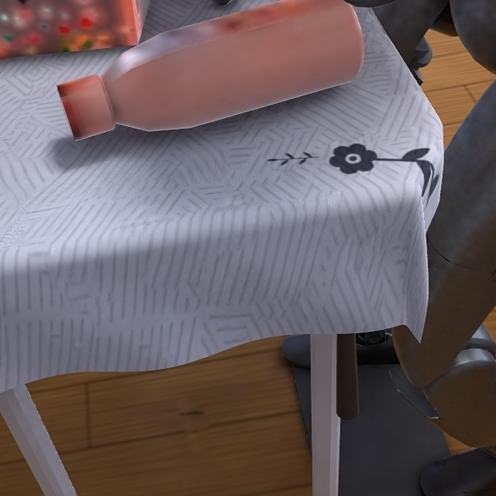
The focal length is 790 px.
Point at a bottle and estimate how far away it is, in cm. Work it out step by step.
Location: (233, 47)
Endpoints: (63, 112), (361, 27)
Size in pixels = √((361 − 63)² + (112 − 27)²) = 310 px
True size ≈ 17.7 cm
Distance from the camera = focal length × true size ÷ size in pixels = 790 × 17.7 ÷ 310 = 45.1 cm
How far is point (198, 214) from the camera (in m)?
0.431
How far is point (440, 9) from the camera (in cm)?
75.5
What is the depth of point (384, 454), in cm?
113.1
